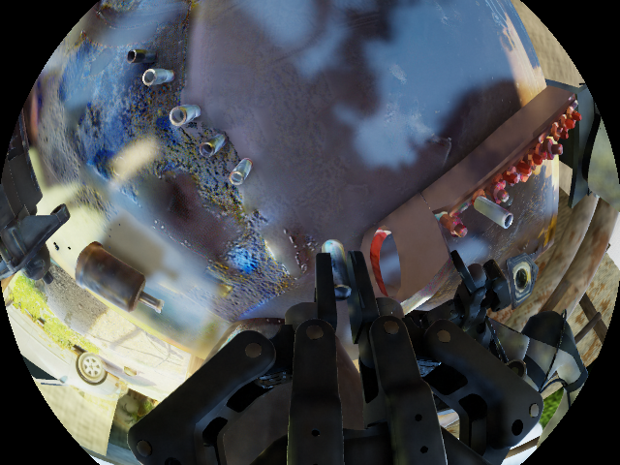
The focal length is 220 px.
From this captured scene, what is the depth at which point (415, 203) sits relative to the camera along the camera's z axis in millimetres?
193

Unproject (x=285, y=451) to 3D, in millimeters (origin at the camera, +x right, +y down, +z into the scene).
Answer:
(-6, 53, 32)

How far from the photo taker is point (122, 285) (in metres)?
0.238

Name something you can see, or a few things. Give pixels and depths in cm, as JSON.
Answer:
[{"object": "fuel filter", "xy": [115, 287], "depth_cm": 23.0}, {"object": "silver socket", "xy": [488, 205], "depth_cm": 11.9}]

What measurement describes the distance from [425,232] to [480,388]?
0.453 ft

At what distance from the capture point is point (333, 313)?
0.229 feet

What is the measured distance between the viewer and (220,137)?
0.161 m

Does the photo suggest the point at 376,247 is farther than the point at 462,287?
Yes

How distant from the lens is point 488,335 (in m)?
0.170

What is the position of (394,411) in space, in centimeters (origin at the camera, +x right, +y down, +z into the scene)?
(2.0, 4.3, 3.6)

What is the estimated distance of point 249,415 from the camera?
19.2 centimetres

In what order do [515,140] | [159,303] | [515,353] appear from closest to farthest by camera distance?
[515,140] → [515,353] → [159,303]

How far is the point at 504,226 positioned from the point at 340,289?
0.122m

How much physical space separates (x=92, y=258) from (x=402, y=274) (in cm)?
42.0

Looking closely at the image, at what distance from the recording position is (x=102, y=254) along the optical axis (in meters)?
0.235

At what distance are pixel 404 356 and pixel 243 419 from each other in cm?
25.7

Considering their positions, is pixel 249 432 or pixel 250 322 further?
pixel 250 322

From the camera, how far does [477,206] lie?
5.18 inches
